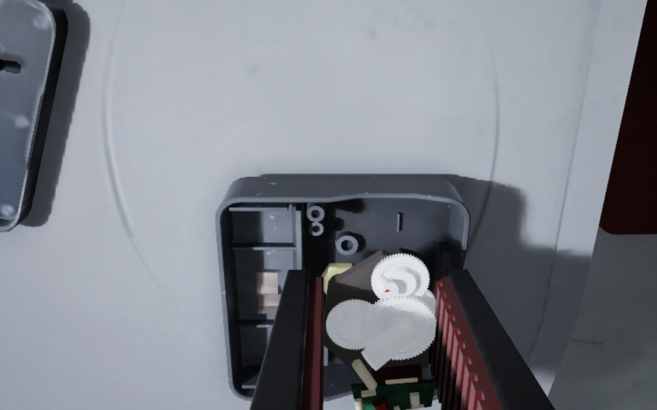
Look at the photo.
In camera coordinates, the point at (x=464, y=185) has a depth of 134mm.
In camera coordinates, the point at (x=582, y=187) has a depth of 134mm.
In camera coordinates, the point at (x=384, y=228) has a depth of 133mm.
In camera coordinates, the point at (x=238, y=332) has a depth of 138mm.
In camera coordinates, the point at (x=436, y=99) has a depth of 126mm.
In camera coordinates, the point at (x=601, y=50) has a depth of 121mm.
